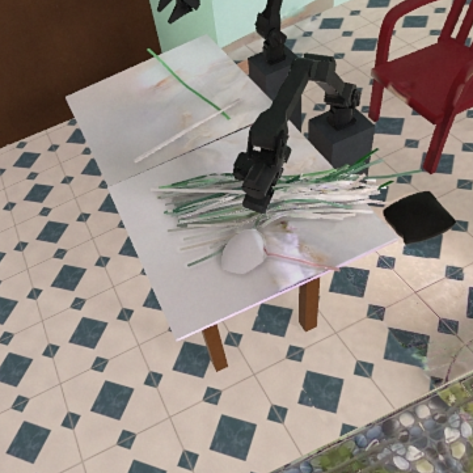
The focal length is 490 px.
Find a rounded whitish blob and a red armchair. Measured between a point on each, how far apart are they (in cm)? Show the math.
Rounded whitish blob: at (235, 258), depth ≈ 124.1 cm
Red armchair: at (431, 72), depth ≈ 186.7 cm
Difference in the image plane ≈ 113.3 cm
Depth difference = 186.7 - 124.1 = 62.6 cm
Distance = √(difference in the image plane² + depth difference²) = √(113.3² + 62.6²) = 129.4 cm
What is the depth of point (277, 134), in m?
1.01
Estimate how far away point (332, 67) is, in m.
1.12
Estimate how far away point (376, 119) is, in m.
2.17
